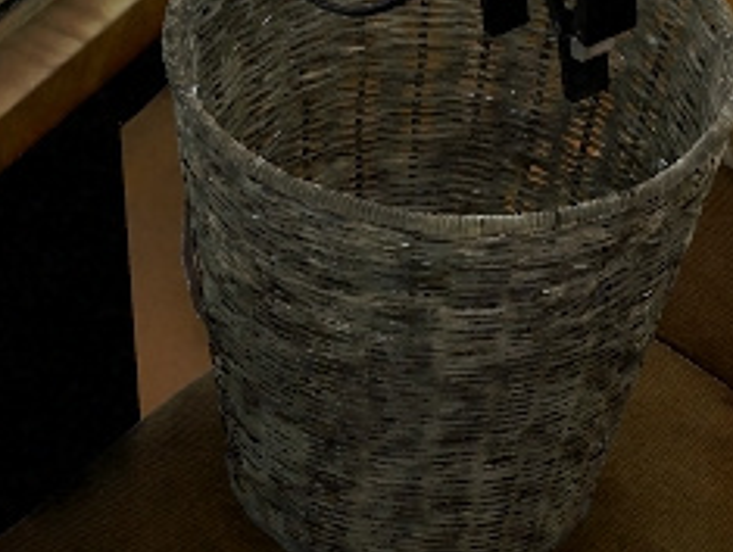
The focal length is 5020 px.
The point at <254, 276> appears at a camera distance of 7.9 feet.
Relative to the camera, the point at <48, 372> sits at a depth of 8.4 feet.
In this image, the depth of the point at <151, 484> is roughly 8.5 feet.
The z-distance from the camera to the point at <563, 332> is 7.9 feet.
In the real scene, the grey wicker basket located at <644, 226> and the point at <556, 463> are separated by 0.6 feet, point to point.
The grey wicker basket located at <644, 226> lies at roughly 7.8 feet from the camera.
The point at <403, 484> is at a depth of 8.1 feet.
